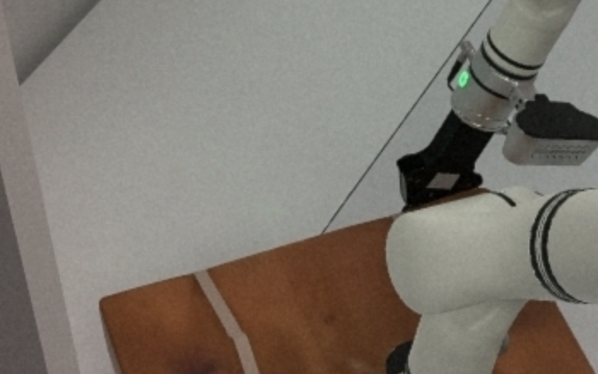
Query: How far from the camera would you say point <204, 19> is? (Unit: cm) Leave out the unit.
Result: 234
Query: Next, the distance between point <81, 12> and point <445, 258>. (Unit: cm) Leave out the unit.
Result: 115
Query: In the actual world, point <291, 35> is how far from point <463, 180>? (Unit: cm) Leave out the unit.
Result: 46
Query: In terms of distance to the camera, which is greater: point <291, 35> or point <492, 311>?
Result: point <291, 35>
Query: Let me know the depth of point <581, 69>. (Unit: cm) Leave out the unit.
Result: 225
